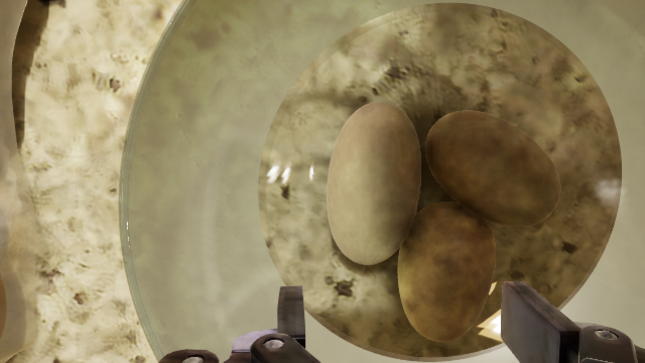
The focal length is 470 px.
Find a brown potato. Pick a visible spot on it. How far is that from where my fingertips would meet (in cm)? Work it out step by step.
Where the fingertips would meet: pixel (398, 302), depth ≈ 16.9 cm
Brown potato: pixel (453, 275), depth ≈ 24.1 cm
Forward = object depth - fingertip depth = 24.1 - 16.9 = 7.2 cm
Right of the fingertips ≈ 3.9 cm
Down from the fingertips ≈ 0.5 cm
Distance = √(forward² + right² + down²) = √(7.2² + 3.9² + 0.5²) = 8.2 cm
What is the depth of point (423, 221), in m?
0.254
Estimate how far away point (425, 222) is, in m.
0.252
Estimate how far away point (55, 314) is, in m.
0.298
